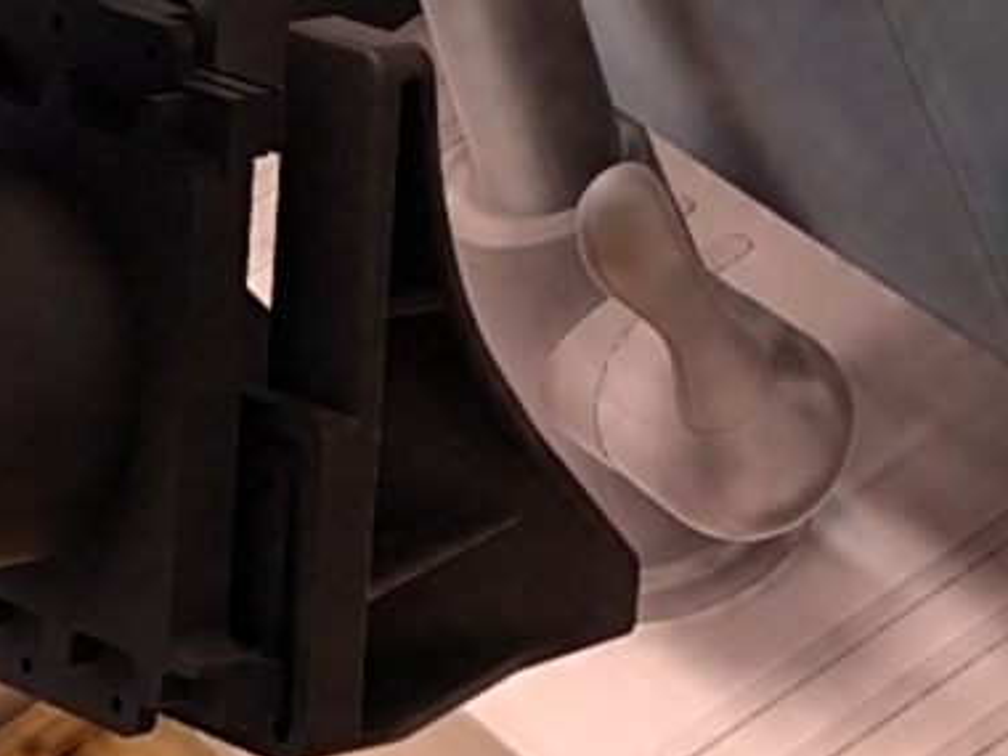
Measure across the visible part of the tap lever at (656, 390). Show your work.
Real span ≈ 3.3 cm
Edge pixels: (602, 444), (753, 298)
Span in pixels = √((753 − 602)² + (444 − 298)²) = 210 px
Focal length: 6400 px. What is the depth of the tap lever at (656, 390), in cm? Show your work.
Distance = focal length × real span ÷ span in pixels = 6400 × 3.3 ÷ 210 = 100.6 cm
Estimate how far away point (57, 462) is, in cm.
85.6
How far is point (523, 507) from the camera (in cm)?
91.9
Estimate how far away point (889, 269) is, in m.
1.007
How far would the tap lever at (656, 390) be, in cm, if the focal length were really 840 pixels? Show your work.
Distance = focal length × real span ÷ span in pixels = 840 × 3.3 ÷ 210 = 13.2 cm
